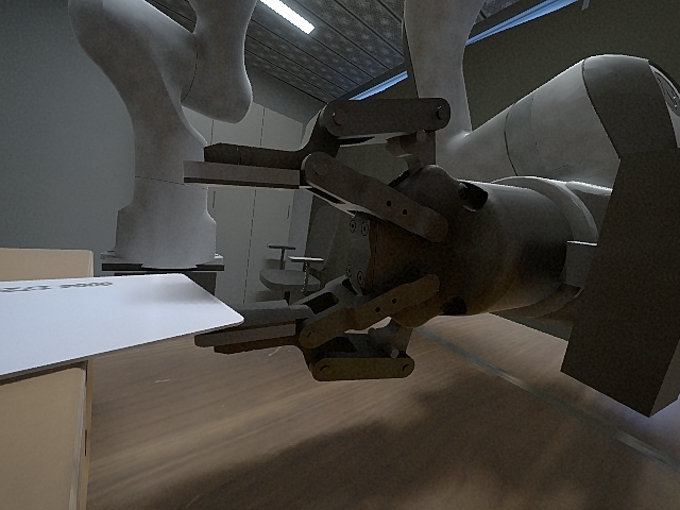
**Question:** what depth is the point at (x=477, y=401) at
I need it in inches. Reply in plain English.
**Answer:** Seen from the camera, the point at (x=477, y=401) lies at a depth of 8 in.

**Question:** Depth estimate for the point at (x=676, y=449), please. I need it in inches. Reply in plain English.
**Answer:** The point at (x=676, y=449) has a depth from the camera of 7 in.

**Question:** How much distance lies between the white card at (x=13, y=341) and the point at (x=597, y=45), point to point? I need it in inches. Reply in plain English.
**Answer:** The direct distance between the white card at (x=13, y=341) and the point at (x=597, y=45) works out to 78 in.

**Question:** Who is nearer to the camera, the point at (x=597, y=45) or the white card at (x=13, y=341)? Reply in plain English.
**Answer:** When the point at (x=597, y=45) and the white card at (x=13, y=341) are compared by distance to the camera, the closer is the white card at (x=13, y=341).

